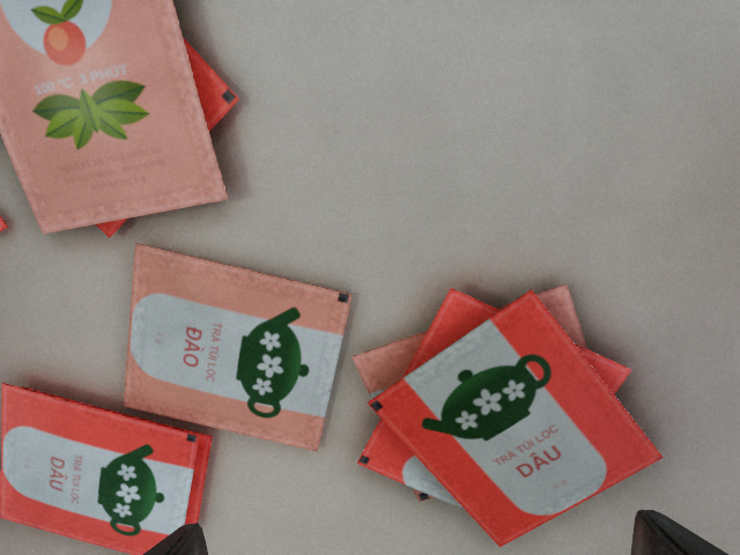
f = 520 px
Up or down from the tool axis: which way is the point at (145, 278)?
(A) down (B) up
B
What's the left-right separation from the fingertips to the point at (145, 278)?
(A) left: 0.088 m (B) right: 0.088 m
A
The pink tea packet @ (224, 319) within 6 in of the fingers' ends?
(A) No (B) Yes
B
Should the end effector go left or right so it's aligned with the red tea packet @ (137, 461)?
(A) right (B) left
B
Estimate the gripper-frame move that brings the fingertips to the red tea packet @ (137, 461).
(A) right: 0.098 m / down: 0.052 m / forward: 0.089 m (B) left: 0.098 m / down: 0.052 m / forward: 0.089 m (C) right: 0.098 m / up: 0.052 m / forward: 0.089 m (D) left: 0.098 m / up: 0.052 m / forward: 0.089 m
B
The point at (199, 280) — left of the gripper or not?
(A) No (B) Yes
B
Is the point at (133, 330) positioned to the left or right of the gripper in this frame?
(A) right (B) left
B
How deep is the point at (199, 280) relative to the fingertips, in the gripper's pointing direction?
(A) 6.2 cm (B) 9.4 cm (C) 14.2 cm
B
